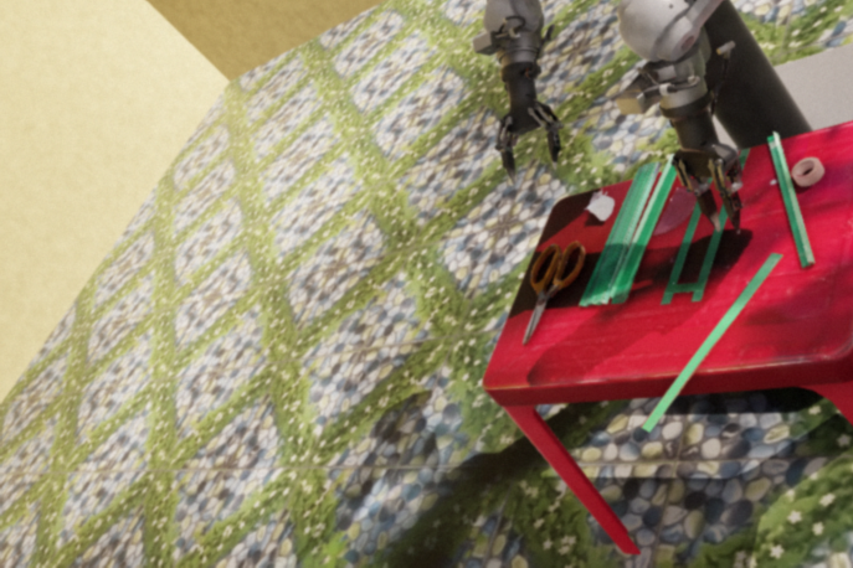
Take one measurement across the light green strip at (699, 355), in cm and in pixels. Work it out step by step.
Real size ≈ 30.3 cm
Opposite edges: (644, 430), (776, 254)
Size in pixels = √((776 − 644)² + (430 − 254)²) = 220 px
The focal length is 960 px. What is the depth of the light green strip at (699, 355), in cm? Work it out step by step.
Depth = focal length × real size / size in pixels = 960 × 30.3 / 220 = 132.2 cm
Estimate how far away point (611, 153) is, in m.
2.708
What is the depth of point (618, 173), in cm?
262.0
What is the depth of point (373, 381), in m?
2.729
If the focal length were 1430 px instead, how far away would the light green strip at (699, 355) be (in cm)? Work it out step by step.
Depth = focal length × real size / size in pixels = 1430 × 30.3 / 220 = 196.9 cm
